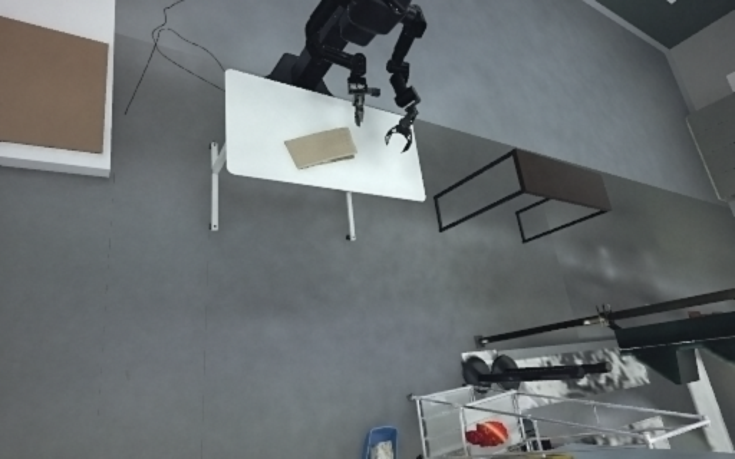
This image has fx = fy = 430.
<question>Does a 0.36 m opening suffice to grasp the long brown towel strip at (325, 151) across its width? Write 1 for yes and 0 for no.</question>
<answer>1</answer>
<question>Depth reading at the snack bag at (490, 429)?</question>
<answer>2.62 m.</answer>
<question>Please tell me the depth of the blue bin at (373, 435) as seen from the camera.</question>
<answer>2.75 m.</answer>
